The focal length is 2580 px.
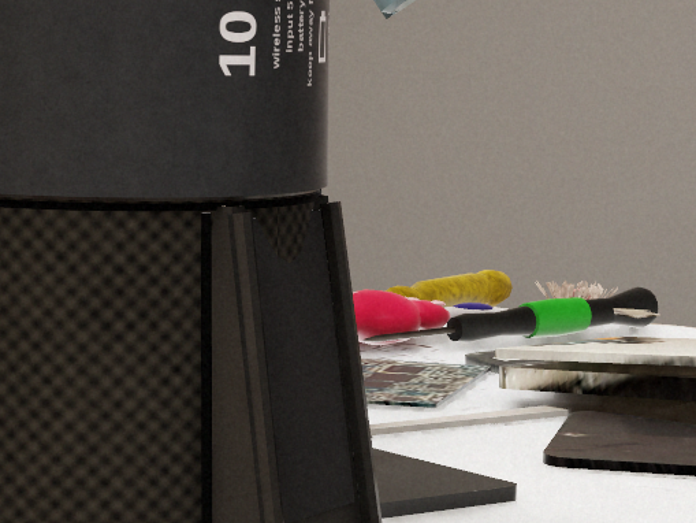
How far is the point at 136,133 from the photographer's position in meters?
0.431

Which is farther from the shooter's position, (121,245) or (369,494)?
(369,494)

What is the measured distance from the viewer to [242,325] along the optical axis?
43.8 cm

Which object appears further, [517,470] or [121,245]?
[517,470]

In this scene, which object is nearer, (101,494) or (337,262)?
(101,494)

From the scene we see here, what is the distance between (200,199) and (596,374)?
378 mm

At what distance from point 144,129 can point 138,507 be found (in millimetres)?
64

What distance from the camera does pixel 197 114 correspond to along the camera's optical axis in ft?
1.425

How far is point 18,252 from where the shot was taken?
1.426 feet

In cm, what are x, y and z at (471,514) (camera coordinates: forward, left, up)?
(65.4, -3.1, -6.4)

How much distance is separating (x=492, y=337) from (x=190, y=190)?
0.543m

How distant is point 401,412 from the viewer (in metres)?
0.809

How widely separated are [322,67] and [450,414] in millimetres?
360

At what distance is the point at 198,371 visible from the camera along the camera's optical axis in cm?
44.0

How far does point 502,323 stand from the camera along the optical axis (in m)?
0.969

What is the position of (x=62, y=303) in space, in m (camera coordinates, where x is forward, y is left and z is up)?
(0.434, 0.048, -0.007)

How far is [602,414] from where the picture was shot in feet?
2.603

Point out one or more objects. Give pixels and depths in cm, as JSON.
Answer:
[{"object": "thin metal strip", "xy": [492, 416], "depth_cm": 78.9}, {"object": "black green screwdriver", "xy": [513, 321], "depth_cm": 97.3}, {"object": "blue-green circuit board", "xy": [378, 379], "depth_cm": 85.9}, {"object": "black phone screen", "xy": [410, 475], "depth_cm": 67.9}]
